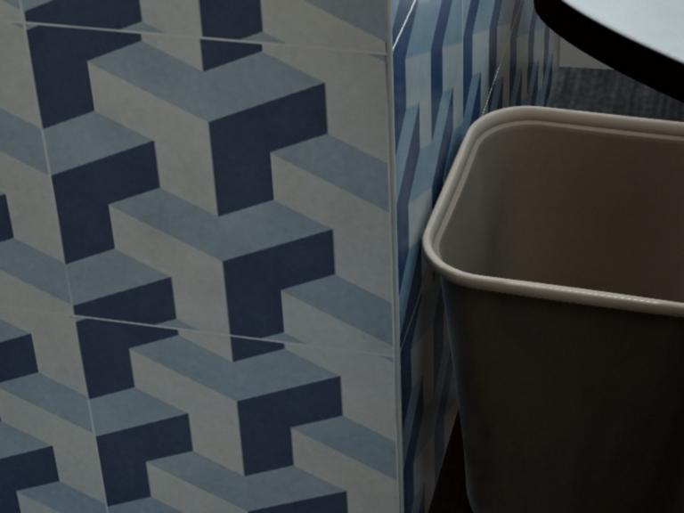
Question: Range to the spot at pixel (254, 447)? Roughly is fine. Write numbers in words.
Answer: One hundred eight centimetres

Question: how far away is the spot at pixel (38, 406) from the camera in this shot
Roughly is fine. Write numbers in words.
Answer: One hundred eleven centimetres

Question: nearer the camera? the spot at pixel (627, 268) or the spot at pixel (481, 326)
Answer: The spot at pixel (481, 326)

